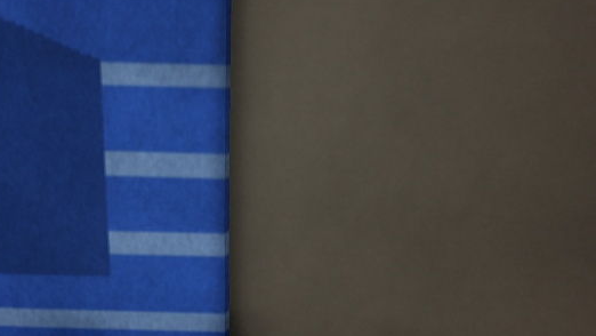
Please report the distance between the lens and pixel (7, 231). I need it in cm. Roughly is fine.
The depth is 12 cm.
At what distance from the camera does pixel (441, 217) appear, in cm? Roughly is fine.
Maybe 14 cm.
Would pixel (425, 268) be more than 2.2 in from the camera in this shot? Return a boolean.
true
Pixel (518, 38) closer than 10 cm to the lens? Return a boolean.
false
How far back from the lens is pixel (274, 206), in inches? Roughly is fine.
I'd estimate 5 in.
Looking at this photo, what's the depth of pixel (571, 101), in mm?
Roughly 132 mm from the viewpoint.
